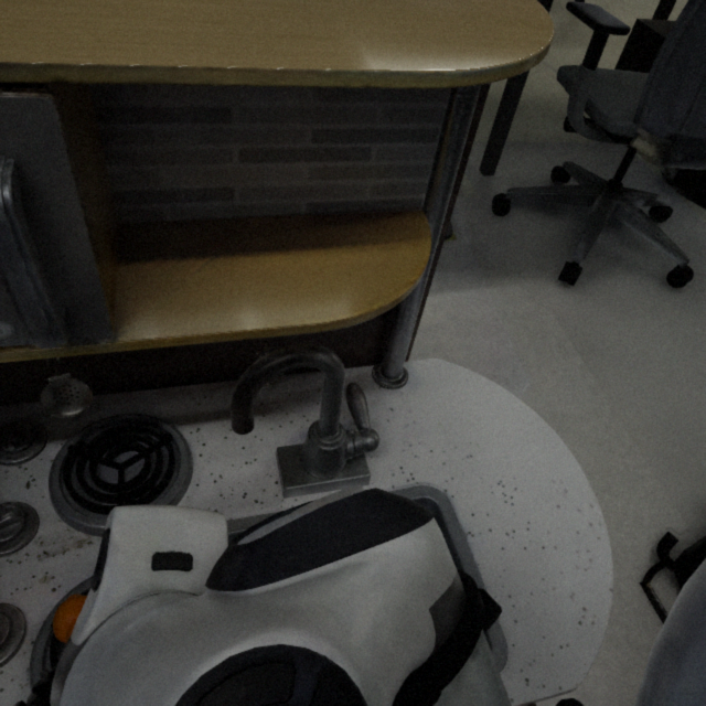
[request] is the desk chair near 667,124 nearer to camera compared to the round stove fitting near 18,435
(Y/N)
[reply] N
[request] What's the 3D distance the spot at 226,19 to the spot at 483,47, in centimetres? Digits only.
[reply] 14.3
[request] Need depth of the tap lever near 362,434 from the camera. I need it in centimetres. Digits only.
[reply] 58.9
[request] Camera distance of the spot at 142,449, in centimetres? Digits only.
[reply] 58.4
